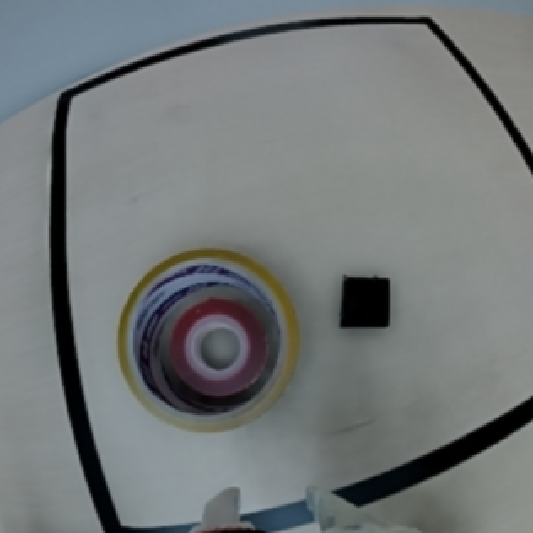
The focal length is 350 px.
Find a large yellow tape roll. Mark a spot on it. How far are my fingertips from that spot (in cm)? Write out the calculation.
Where the fingertips would meet: at (271, 493), depth ≈ 14.1 cm
Large yellow tape roll: at (135, 323), depth ≈ 17.3 cm
Ahead = object depth - fingertip depth = 17.3 - 14.1 = 3.2 cm
Right of the fingertips ≈ -7.1 cm
Down from the fingertips ≈ -7.7 cm
Distance = √(ahead² + right² + down²) = √(3.2² + (-7.1)² + (-7.7)²) = 11.0 cm
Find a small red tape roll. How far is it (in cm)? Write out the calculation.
Pixel: (255, 353)
Edges: (196, 303), (239, 391)
Apparent size = √((239 - 196)² + (391 - 303)²) = 98 px
Physical size ≈ 5.6 cm
Depth = focal length × physical size / apparent size = 350 × 5.6 / 98 = 20.0 cm
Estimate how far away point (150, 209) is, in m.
0.236
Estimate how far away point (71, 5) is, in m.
0.341
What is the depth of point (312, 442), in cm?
19.4
